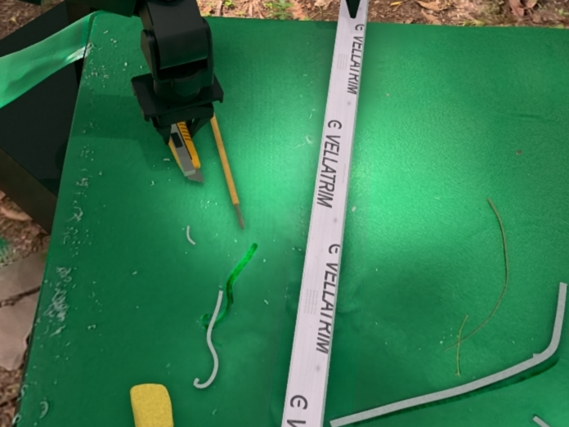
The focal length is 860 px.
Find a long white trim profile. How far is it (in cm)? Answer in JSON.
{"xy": [299, 422], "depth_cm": 86.2}
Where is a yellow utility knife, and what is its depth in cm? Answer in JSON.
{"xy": [183, 157], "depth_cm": 109.4}
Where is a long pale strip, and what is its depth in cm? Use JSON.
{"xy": [418, 401], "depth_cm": 90.3}
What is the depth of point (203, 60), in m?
1.01
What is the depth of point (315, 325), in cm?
93.1
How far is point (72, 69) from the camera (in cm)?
201.1
